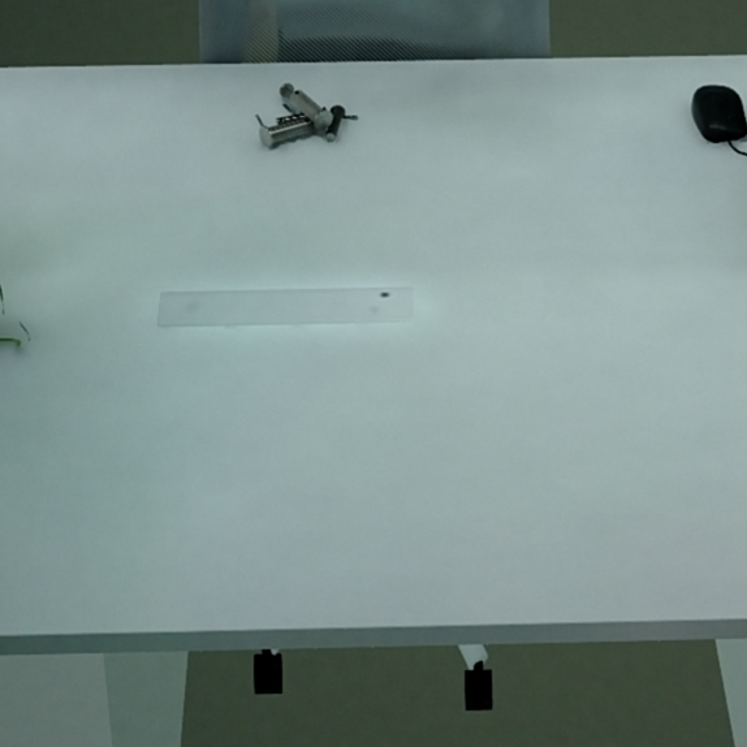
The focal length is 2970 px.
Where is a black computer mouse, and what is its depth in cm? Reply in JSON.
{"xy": [719, 106], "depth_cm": 374.6}
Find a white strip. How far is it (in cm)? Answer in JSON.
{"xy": [263, 312], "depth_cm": 338.8}
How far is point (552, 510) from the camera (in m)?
3.08
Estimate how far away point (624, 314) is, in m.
3.40
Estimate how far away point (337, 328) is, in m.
3.37
